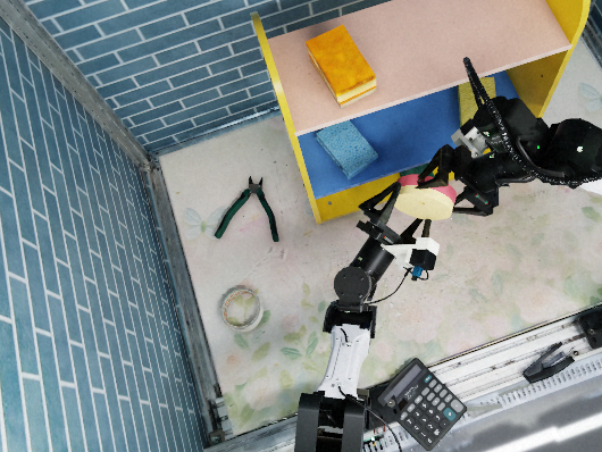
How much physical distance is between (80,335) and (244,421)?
19.19 inches

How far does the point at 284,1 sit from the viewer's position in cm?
118.3

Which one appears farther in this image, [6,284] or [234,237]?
[234,237]

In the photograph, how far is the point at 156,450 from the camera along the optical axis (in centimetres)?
94.8

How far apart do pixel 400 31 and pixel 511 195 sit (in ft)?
1.64

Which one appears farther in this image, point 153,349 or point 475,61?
point 153,349

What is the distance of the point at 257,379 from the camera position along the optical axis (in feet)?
4.03

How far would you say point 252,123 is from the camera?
4.831 feet

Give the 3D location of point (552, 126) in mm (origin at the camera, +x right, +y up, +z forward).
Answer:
(357, 141, 800)

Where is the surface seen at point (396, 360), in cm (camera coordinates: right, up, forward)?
(20.3, -28.5, 119.8)

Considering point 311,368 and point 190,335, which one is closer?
point 311,368

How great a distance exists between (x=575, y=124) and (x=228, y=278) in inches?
32.17

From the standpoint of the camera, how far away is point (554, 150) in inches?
29.60

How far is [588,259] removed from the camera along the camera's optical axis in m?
1.21

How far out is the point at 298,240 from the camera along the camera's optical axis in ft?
4.36

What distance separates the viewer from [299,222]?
52.96 inches
